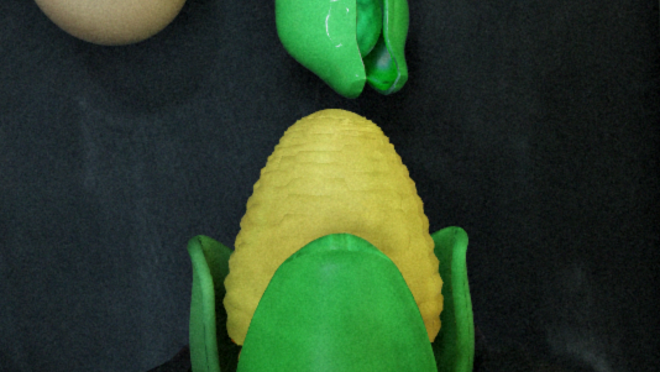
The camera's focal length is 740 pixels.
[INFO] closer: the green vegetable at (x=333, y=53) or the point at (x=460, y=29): the green vegetable at (x=333, y=53)
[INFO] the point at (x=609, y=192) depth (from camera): 214 mm
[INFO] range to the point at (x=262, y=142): 207 mm
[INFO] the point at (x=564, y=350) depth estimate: 217 mm
